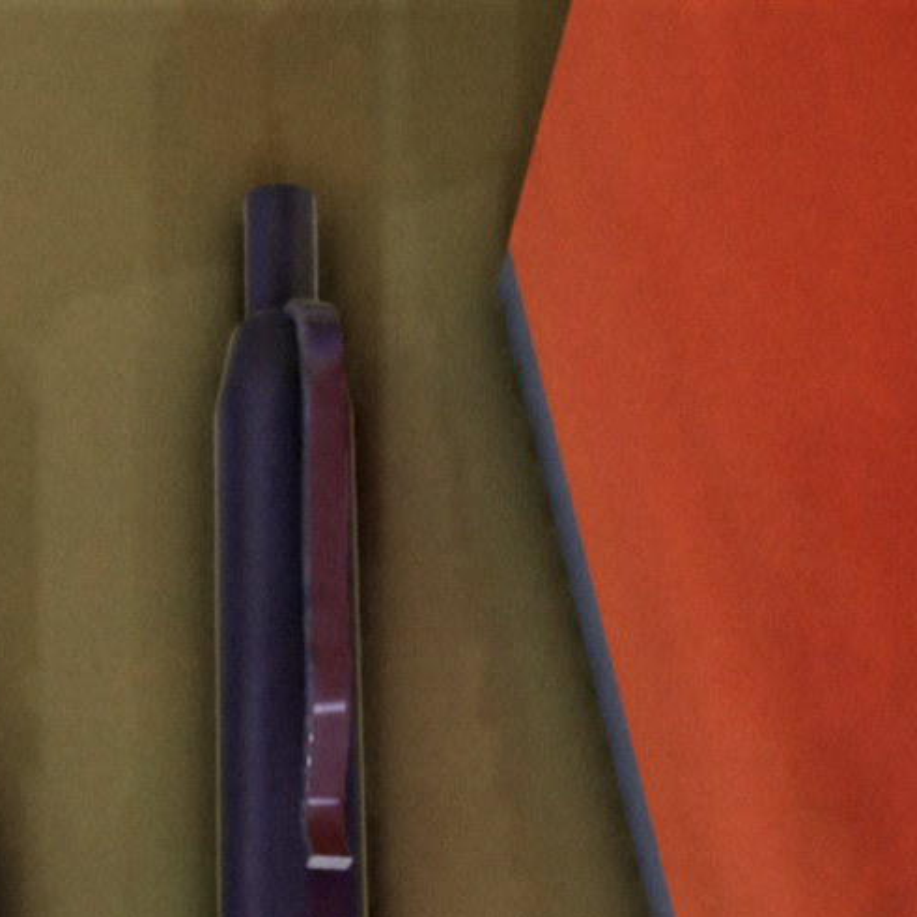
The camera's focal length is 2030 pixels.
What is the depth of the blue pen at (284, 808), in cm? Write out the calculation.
Real span: about 1.1 cm
Opposite edges: (216, 808), (363, 808)
Span in the image = 363 - 216 = 147 px
Depth = focal length * real span / span in the image = 2030 * 1.1 / 147 = 15.2 cm
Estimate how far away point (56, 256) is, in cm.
17.5
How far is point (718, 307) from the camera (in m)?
0.113
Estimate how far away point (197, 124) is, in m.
0.178
